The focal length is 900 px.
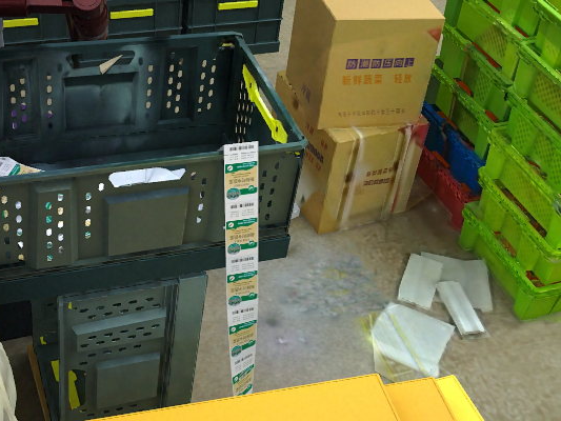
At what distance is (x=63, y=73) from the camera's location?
178.0cm

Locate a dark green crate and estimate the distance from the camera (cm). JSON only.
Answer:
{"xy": [147, 216], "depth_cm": 159.3}

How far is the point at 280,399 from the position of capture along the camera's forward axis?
1.130 metres

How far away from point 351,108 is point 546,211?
62.6 centimetres

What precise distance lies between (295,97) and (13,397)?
167.6cm

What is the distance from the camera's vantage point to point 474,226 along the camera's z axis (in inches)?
109.12

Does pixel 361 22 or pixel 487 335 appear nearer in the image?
pixel 361 22

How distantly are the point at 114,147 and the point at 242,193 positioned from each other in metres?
0.468

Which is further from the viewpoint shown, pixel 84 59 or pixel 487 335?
pixel 84 59

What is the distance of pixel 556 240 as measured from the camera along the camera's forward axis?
8.082 ft

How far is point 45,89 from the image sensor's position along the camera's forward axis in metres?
1.790

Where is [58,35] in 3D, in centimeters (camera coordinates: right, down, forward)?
(-80.4, -63.4, 323.6)

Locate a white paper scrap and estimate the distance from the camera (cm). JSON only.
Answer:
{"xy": [474, 271], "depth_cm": 279.3}

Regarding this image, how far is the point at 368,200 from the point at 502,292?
1.634ft

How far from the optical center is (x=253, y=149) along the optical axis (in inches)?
62.18

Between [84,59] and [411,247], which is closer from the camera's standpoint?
[411,247]

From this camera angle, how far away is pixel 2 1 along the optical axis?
1.820 metres

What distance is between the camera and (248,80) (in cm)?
183.7

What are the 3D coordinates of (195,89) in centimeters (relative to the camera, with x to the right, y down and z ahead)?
(-18.4, -26.0, 192.8)

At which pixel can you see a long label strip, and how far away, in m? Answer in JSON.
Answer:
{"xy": [235, 247], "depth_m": 1.651}
